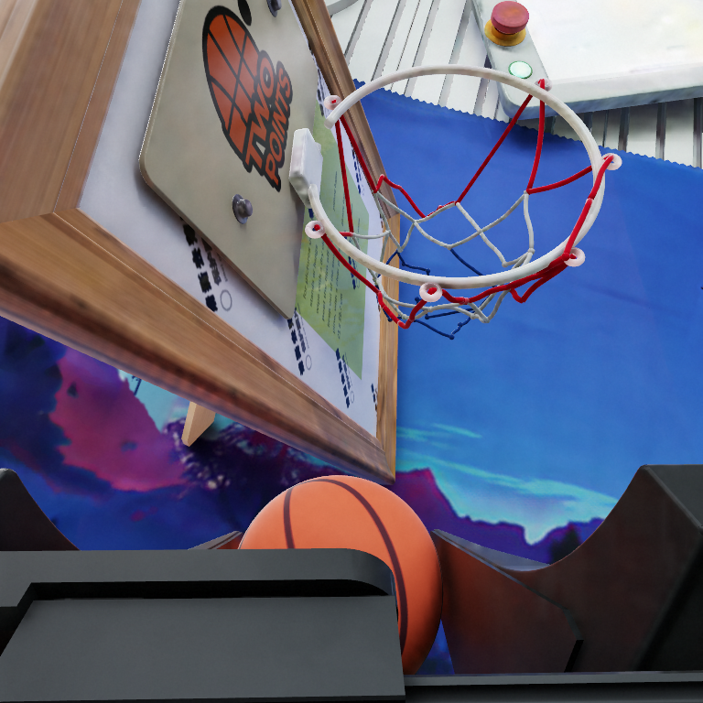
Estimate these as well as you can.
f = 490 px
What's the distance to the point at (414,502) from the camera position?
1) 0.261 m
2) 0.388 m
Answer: 2)
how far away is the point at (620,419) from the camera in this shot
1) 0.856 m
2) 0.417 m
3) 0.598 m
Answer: 2)
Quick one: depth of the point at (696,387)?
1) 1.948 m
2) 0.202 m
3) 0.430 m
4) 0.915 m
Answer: 3)
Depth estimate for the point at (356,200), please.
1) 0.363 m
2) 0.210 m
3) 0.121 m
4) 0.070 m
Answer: 1)
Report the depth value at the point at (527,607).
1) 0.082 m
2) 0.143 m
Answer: 1)
